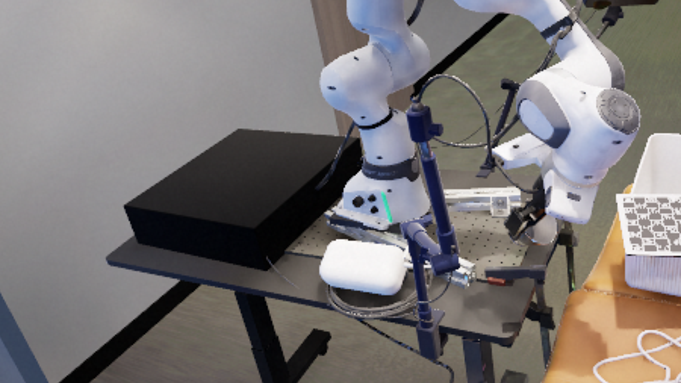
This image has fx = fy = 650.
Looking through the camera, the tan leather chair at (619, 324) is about 1.18 metres away.
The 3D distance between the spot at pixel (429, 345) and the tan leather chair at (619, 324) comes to 0.35 metres.
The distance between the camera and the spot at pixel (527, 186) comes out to 1.59 metres.
